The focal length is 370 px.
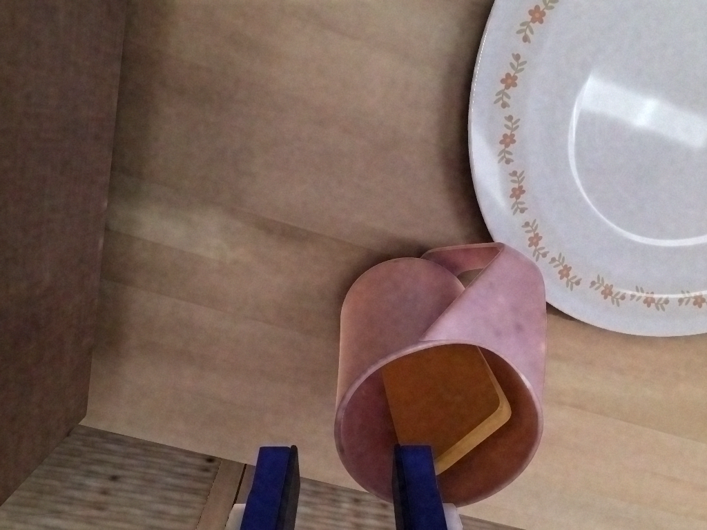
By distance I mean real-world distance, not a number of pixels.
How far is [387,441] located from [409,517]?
0.083m

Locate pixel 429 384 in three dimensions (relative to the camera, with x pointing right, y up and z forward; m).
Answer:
(0.036, -0.056, 0.174)

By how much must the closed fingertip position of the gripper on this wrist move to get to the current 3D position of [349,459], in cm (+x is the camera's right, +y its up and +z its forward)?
(0.1, -1.0, 2.2)

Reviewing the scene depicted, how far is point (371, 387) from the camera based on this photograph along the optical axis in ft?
0.701

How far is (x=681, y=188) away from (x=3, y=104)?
301 millimetres

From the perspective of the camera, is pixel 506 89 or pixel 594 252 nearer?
pixel 506 89

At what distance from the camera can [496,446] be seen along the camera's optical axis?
0.530 ft

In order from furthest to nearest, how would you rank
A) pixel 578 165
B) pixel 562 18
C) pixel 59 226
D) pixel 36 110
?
pixel 578 165
pixel 562 18
pixel 59 226
pixel 36 110

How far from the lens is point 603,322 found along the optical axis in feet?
0.711

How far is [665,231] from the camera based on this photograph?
215 millimetres

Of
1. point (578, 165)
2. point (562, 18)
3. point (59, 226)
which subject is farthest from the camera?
point (578, 165)

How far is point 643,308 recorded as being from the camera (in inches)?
8.54

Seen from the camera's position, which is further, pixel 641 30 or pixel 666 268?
pixel 666 268

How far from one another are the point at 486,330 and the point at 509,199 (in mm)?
91

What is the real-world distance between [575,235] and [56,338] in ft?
0.871

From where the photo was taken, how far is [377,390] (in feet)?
0.702

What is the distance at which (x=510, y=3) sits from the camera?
6.55 inches

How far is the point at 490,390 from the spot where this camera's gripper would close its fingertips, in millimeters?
63

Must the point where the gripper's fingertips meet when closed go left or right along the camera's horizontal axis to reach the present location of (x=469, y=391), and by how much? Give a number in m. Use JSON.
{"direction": "right", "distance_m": 0.051}

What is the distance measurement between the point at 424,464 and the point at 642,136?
204 millimetres

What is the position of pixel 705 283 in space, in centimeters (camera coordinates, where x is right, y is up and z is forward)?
(20.4, -1.1, 21.6)

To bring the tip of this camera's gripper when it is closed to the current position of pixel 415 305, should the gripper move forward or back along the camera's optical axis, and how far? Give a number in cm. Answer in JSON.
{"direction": "forward", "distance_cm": 3.3}

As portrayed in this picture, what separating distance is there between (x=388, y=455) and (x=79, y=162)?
180 mm

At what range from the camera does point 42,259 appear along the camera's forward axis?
14.1cm

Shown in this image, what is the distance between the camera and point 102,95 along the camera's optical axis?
0.148 metres

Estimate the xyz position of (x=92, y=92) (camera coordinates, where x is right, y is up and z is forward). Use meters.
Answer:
(-0.100, 0.066, 0.142)

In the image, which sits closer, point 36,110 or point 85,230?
point 36,110
